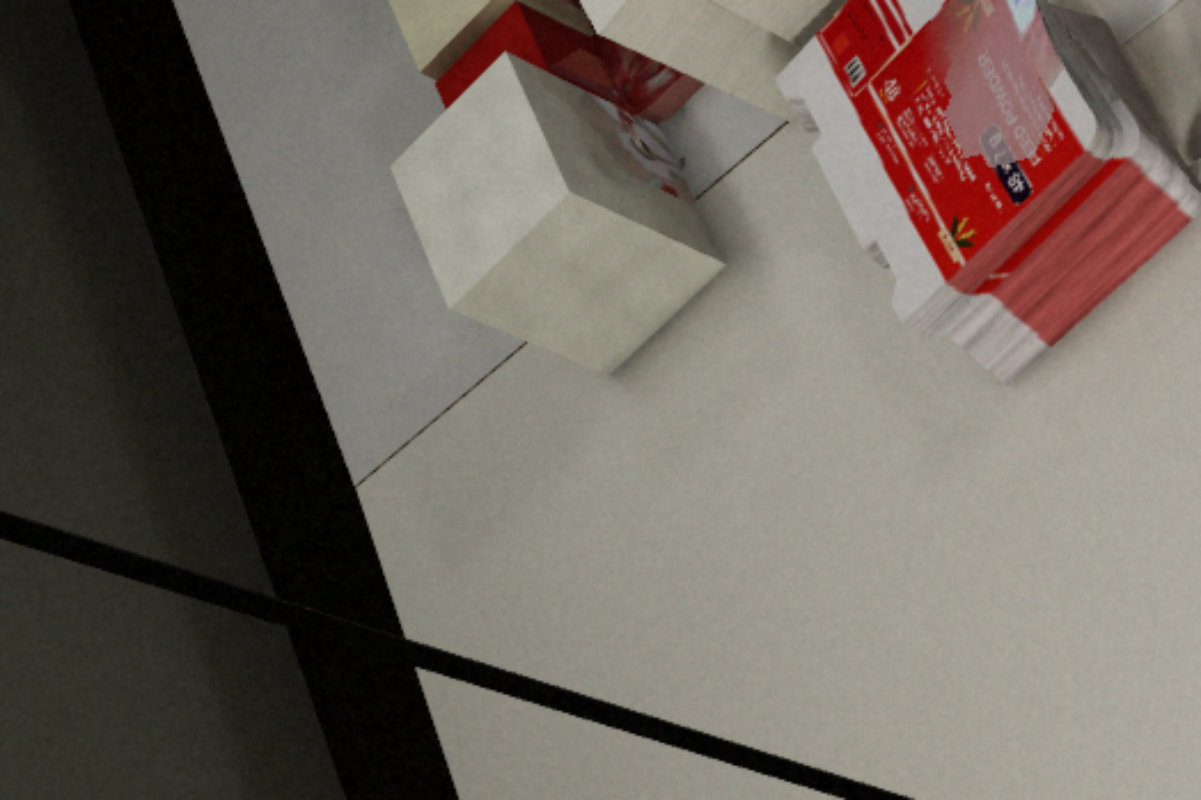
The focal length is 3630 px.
From this photo, how wide is the white parcel at x=578, y=253?
(A) 30 centimeters (B) 14 centimeters
Answer: A
Work out how far the white parcel at x=578, y=253 is from the camera's viewpoint.
(A) 350 centimeters (B) 731 centimeters
Answer: A
